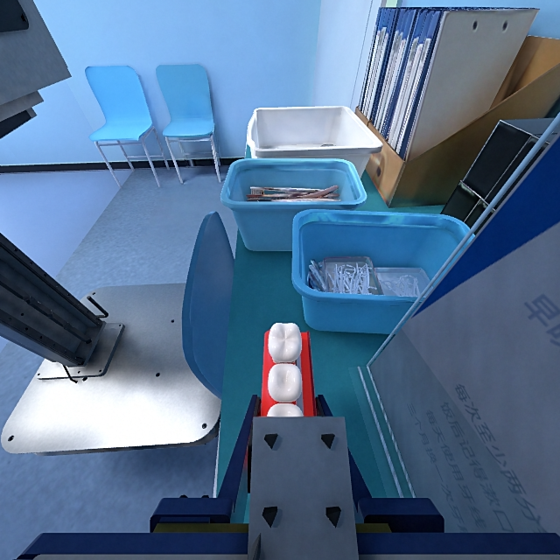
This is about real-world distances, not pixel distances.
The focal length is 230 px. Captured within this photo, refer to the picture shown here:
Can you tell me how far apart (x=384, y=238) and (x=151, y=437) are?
0.70 meters

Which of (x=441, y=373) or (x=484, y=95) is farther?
(x=484, y=95)

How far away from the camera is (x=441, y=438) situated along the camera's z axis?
184mm

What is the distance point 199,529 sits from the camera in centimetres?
7.3

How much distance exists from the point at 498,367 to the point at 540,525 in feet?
0.25

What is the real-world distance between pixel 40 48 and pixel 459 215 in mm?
683

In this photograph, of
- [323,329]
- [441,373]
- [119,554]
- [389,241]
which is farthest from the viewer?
[389,241]

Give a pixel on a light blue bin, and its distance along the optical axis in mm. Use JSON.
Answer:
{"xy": [277, 227], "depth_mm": 397}

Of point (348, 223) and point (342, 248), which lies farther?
point (342, 248)

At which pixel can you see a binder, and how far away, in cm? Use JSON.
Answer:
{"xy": [423, 60], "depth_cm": 41.5}

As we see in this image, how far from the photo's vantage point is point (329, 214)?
0.34 m

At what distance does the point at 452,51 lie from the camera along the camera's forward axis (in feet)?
1.31

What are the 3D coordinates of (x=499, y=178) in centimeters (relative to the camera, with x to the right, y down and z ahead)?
(33.9, -15.8, 36.1)

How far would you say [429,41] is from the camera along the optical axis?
39.7 cm

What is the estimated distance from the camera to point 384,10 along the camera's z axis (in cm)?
54.8

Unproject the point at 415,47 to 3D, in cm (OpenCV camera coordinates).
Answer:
(25.6, -43.9, 44.2)

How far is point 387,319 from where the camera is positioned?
29.6cm

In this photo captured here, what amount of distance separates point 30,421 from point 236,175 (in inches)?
32.13

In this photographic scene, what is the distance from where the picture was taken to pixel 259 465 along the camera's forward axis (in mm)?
64
